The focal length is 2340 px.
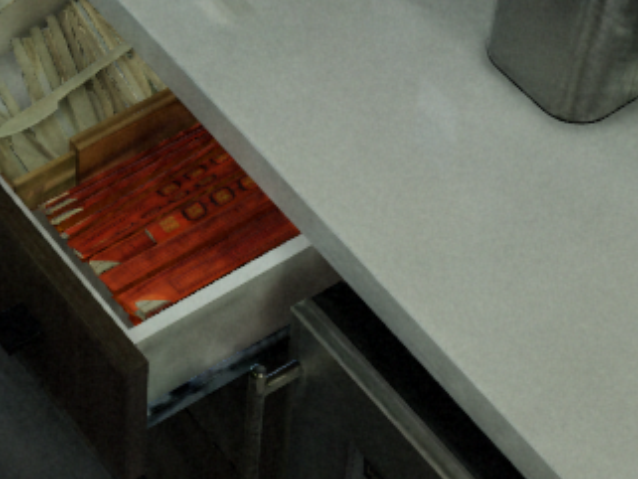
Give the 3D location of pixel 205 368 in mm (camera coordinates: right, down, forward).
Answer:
(-89, 102, 1840)

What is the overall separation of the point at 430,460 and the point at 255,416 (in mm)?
177

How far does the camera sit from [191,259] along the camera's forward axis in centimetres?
186.0

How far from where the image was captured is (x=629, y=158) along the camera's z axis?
1.802m

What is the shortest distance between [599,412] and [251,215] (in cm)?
37.2

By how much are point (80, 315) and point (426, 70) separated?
34.1 cm

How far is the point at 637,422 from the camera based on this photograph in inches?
65.03

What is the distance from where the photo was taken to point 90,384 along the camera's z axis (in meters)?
1.778

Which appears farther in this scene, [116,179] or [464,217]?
[116,179]

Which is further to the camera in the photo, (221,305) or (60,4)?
(60,4)

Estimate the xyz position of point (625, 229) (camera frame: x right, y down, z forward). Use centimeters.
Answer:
(22.8, -0.8, 175.8)

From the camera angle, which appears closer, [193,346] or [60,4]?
[193,346]

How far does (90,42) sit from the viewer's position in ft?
6.545

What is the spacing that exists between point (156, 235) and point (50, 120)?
15.8 cm

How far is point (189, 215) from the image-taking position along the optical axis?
1.893 meters

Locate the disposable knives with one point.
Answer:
(10, 161)

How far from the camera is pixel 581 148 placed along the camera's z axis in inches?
71.03

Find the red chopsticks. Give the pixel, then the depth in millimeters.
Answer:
[84,243], 1870 millimeters

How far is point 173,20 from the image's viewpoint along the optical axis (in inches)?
73.04
